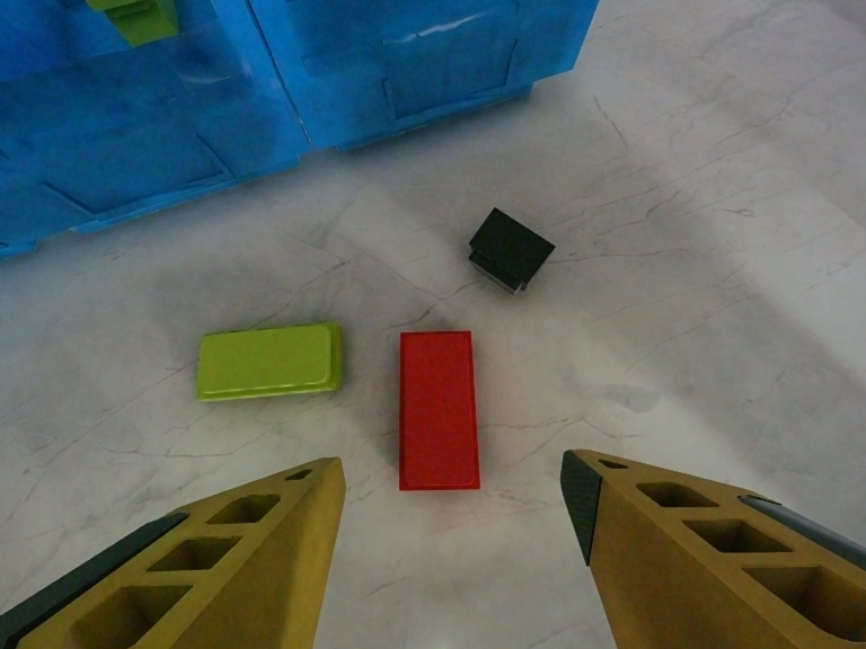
the green block at column 286, row 373 distance to camera:
14.0 cm
left/right shift for the green block at column 286, row 373:
7.1 cm to the left
the black block at column 513, row 242 L/R of the fingertips:
Right
lateral correction for the spot at column 753, row 97:
Right
the spot at column 636, row 391 or the spot at column 451, row 433 closer to end-of-arm tool:
The spot at column 451, row 433
